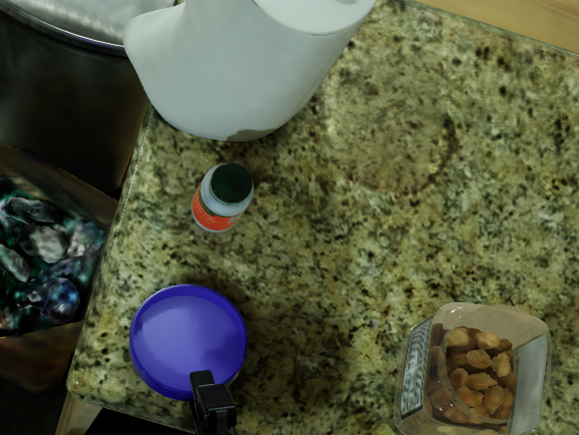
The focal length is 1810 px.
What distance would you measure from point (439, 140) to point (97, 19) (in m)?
0.506

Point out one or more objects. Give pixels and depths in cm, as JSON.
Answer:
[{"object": "bottle", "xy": [209, 214], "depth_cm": 174.8}]

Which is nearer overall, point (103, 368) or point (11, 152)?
point (103, 368)

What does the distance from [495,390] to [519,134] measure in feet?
0.947

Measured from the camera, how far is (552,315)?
1854mm

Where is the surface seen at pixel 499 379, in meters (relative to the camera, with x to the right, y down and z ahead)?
(0.207, 0.160, 1.786)

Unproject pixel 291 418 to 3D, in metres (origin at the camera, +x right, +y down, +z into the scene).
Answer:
(0.002, 0.197, 1.778)

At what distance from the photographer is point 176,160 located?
1.818 m

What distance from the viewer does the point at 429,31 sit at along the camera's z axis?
6.242ft

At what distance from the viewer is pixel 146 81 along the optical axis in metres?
1.803

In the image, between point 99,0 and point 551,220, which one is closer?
point 551,220

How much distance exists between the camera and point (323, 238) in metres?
1.827

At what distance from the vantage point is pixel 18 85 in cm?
238.3

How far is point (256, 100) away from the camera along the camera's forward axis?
67.77 inches

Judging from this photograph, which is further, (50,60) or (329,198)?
(50,60)

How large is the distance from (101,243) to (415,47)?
828 millimetres

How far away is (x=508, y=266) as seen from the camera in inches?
73.14

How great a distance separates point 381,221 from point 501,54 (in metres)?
0.231
